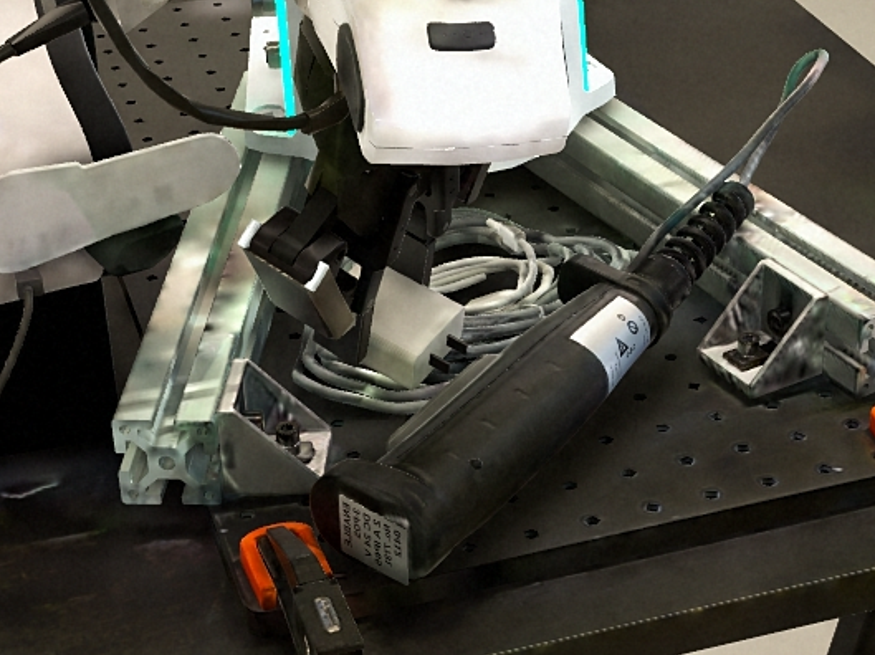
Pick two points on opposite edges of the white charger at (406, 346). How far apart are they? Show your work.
True size ~ 4.0 cm
Opposite edges: (389, 378), (436, 291)
Size in pixels = sqrt((436 - 389)**2 + (378 - 291)**2) = 99 px
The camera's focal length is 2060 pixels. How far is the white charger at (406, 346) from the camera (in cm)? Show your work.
Distance from the camera = focal length * true size / size in pixels = 2060 * 4.0 / 99 = 83.2 cm
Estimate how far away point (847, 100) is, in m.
1.170
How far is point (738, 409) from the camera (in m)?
0.872
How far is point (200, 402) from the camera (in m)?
0.804
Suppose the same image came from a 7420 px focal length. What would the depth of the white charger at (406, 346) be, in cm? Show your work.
Distance from the camera = focal length * true size / size in pixels = 7420 * 4.0 / 99 = 299.8 cm
